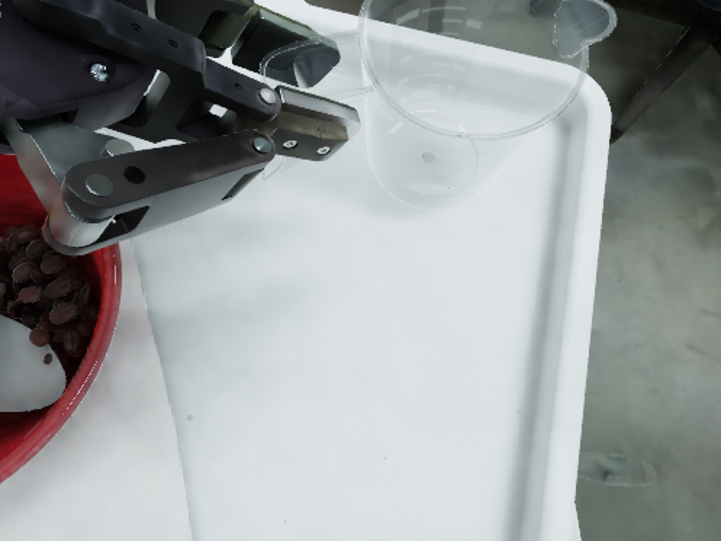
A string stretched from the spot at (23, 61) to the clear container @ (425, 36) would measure 16.9 cm.
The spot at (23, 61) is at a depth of 10.1 cm.
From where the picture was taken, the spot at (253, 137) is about 13.7 cm away.
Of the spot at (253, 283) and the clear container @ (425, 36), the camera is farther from the spot at (253, 283).
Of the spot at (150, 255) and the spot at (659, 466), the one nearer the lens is the spot at (150, 255).
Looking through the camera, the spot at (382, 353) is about 25.3 cm away.
